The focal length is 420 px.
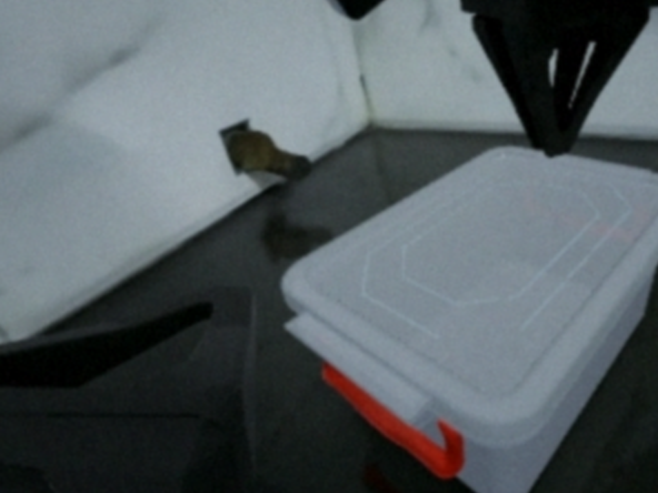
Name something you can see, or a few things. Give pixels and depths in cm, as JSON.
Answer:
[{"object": "plastic lid", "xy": [525, 303], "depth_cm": 15.8}]

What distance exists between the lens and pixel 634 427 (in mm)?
184

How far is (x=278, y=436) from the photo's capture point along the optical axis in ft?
0.862

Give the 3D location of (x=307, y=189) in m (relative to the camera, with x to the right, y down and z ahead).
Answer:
(-0.004, -0.075, 0.547)

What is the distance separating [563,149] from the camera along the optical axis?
203 mm

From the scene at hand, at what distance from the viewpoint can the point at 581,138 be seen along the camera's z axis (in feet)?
1.572

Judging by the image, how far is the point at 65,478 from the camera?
0.068m

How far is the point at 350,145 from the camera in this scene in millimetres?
650

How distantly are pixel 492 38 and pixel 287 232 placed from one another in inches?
12.21

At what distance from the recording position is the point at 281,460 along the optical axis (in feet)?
0.817

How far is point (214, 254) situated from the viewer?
1.533ft

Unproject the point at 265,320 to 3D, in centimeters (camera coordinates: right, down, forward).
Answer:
(-3.3, 5.4, 35.5)
